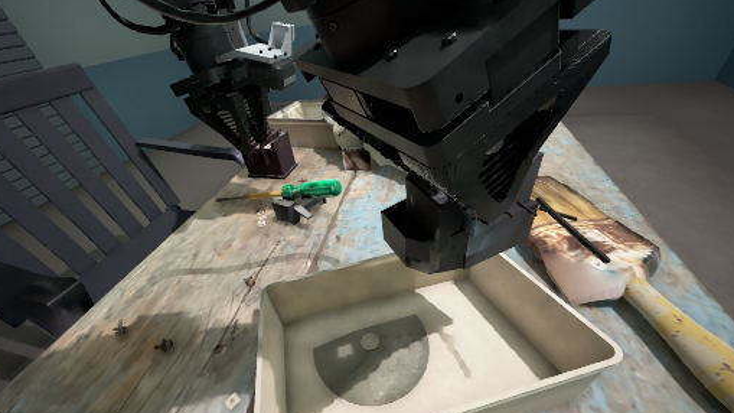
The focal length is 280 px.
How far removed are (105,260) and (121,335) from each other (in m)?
0.70

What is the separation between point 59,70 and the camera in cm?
69.5

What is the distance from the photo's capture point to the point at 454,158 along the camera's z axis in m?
0.08

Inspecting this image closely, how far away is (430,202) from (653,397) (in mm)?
215

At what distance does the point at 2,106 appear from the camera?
0.60 metres

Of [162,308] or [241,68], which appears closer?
[162,308]

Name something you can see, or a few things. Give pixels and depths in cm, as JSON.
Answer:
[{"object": "cream rectangular container", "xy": [480, 361], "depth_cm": 22.0}, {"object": "armchair", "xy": [20, 298], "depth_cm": 37.8}, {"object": "green handled screwdriver", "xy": [320, 189], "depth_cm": 36.9}, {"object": "grey half disc", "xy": [394, 366], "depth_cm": 21.8}]

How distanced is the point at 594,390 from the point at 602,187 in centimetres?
29.2

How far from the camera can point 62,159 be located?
2.272 feet

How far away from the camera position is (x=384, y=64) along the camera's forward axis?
3.13 inches

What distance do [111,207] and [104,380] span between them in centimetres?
78.7

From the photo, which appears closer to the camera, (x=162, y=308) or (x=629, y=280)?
(x=629, y=280)

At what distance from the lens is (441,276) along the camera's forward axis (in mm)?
280

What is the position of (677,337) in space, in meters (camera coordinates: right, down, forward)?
(0.219, 0.094, 0.210)

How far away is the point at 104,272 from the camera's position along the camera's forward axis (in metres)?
0.70

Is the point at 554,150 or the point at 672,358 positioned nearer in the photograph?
the point at 672,358

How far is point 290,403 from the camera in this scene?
0.20 metres

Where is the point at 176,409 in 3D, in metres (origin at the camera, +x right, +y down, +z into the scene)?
(-0.154, 0.163, 0.205)
